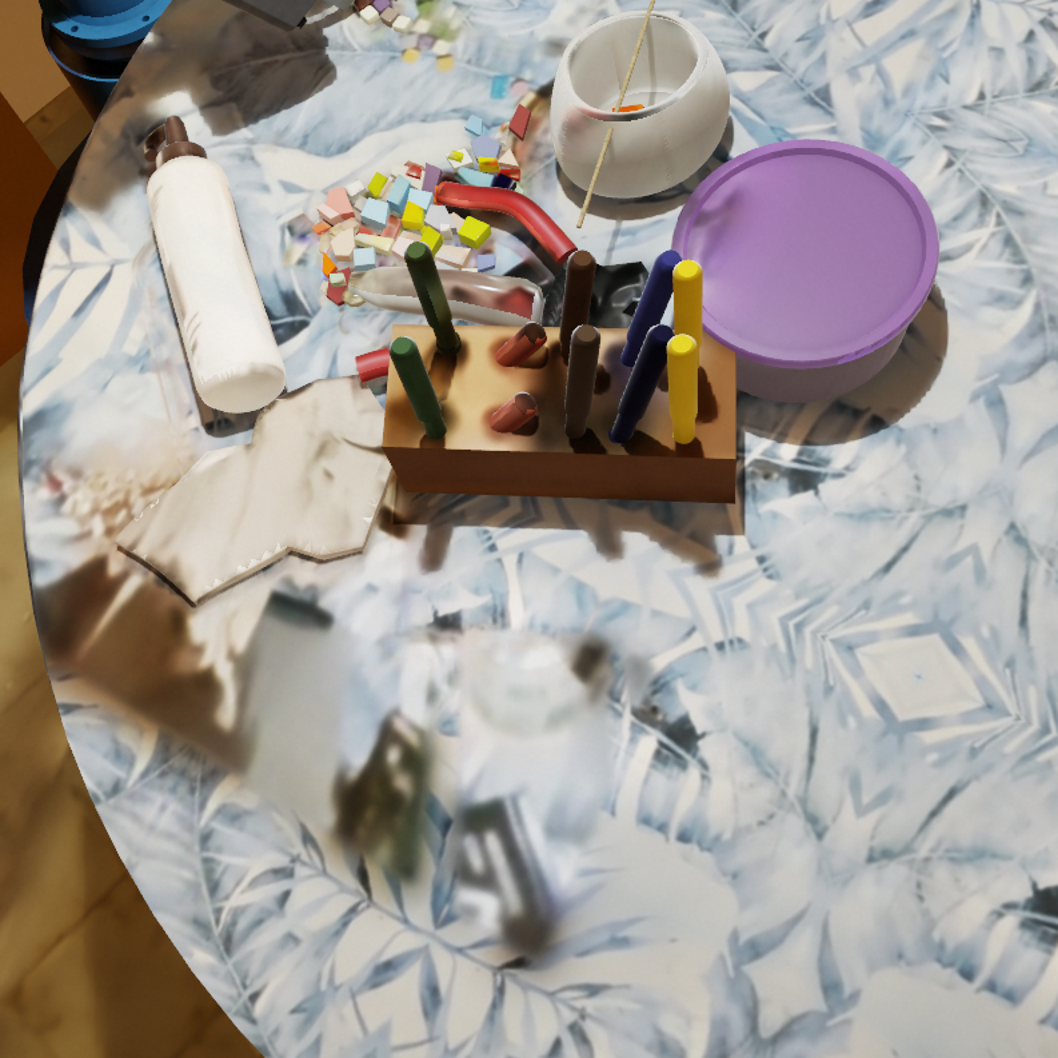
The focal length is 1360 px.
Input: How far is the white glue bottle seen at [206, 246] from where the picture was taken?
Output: 884 mm
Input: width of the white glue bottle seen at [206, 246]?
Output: 56 mm
